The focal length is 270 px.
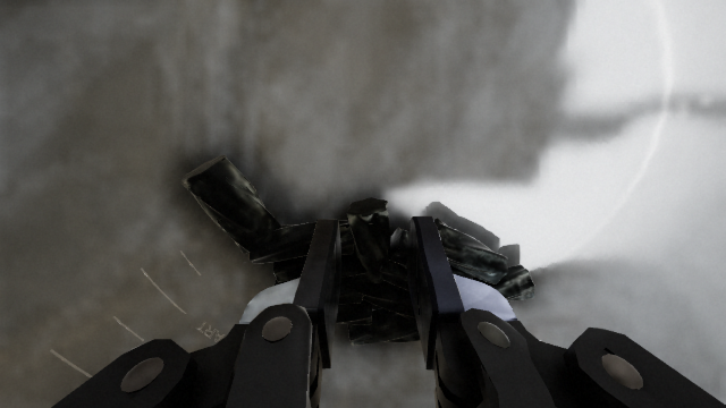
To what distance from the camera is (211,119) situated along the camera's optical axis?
99 millimetres

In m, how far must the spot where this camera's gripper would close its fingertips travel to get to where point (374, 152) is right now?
0.037

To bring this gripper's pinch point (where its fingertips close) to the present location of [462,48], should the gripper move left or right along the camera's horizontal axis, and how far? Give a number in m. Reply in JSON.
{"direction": "right", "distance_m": 0.029}

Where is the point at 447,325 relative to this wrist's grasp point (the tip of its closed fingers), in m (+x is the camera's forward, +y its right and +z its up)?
(-0.038, 0.014, -0.012)

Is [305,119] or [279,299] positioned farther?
[305,119]

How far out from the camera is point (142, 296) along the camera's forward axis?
0.302 feet

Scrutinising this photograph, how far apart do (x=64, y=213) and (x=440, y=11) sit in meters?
0.122

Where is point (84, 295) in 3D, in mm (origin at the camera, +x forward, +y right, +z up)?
(78, -82, -27)

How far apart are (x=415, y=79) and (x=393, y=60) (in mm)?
10

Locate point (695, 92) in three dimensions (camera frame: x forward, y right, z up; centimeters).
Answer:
(9.0, 11.2, 3.8)

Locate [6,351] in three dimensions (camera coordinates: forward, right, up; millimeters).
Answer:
(65, -86, -36)

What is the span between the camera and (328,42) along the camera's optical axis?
8.9 centimetres

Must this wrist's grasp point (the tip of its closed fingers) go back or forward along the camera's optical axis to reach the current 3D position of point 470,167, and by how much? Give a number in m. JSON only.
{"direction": "forward", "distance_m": 0.018}

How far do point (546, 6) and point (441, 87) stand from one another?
0.037m

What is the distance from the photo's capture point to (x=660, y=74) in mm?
91

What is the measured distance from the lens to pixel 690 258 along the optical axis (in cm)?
10.4

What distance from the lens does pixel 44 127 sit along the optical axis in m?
0.062

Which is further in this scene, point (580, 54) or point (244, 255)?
point (244, 255)

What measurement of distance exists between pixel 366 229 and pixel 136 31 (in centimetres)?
9.0

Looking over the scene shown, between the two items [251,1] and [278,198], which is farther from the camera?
[278,198]

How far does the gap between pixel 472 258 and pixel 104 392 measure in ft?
0.380

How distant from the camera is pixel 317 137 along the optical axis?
10.6cm

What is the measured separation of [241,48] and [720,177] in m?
0.173

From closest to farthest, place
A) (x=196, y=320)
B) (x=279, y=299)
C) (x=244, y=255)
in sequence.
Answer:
1. (x=279, y=299)
2. (x=196, y=320)
3. (x=244, y=255)

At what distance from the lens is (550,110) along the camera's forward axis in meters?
0.099

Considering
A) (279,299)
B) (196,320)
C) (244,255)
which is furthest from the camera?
(244,255)

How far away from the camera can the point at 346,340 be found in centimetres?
14.8
